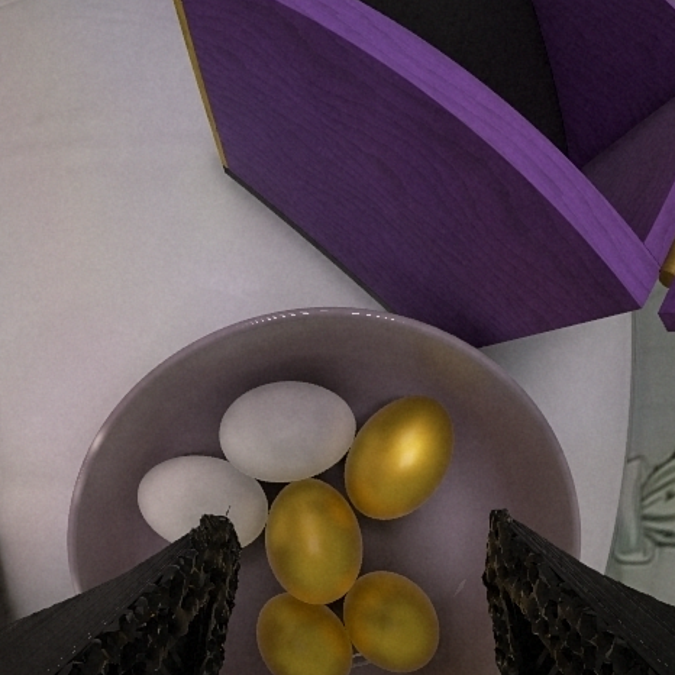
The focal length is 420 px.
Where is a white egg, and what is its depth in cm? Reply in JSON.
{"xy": [257, 433], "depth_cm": 16.1}
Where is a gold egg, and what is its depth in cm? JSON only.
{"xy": [310, 554], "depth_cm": 16.1}
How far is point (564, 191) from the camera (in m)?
0.07
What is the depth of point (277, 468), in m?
0.16
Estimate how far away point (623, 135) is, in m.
0.17
